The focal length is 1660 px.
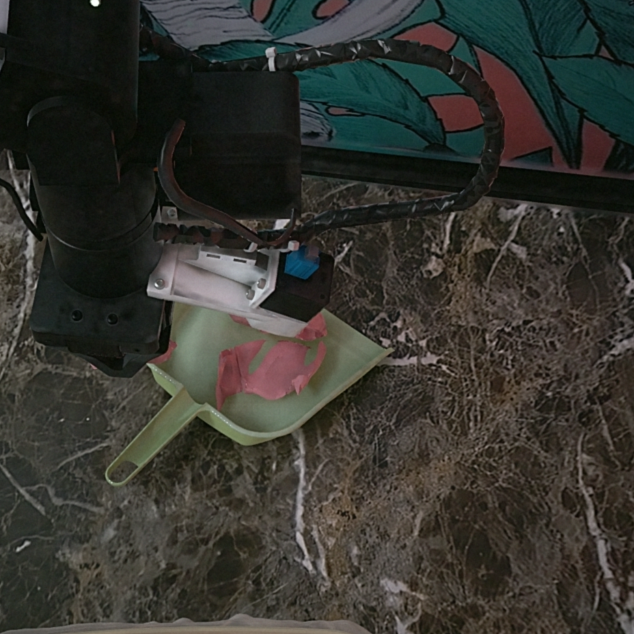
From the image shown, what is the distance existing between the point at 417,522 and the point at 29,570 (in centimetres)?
22.5

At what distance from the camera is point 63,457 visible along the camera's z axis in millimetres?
983

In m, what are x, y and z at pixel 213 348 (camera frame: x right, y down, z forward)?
(-0.064, 0.020, 1.020)

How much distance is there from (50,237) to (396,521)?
0.925 ft

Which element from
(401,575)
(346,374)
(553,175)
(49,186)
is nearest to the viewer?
(49,186)

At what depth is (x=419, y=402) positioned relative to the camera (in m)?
1.003

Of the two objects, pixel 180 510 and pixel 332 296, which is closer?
pixel 180 510

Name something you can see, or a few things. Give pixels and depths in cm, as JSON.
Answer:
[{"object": "pink paper scrap", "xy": [284, 363], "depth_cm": 101.1}]

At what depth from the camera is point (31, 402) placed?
100.2cm

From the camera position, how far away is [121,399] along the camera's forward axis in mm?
1003

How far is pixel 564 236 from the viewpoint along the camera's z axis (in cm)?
106.6

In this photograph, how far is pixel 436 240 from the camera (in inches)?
41.91

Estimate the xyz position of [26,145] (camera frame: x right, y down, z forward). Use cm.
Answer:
(-12.5, -7.4, 71.4)

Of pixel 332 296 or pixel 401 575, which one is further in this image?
pixel 332 296

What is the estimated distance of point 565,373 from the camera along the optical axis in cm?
101.3

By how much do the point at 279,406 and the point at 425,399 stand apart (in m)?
0.089

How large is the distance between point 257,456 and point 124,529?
9.0 centimetres

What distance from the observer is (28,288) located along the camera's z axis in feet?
3.424
